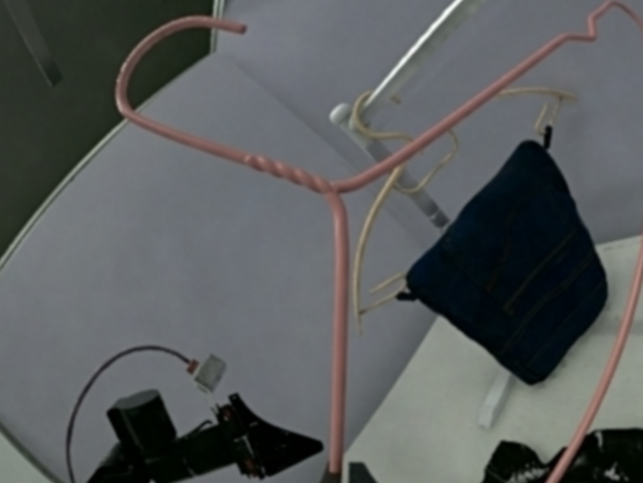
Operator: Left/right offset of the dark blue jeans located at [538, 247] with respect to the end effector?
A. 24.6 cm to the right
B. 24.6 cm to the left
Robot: A.
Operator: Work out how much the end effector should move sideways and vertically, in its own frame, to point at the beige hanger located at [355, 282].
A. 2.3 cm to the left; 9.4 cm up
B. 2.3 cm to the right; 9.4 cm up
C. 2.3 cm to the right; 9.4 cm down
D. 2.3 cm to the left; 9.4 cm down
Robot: C.
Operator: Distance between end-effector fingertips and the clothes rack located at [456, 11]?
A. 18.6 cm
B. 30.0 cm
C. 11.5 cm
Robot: B.
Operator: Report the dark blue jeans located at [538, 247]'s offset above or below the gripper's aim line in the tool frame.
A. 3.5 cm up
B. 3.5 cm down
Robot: B.
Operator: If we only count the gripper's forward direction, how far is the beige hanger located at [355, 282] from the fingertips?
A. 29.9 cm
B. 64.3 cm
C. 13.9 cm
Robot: A.
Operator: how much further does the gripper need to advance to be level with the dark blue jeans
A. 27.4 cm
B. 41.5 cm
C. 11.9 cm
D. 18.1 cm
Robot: A.
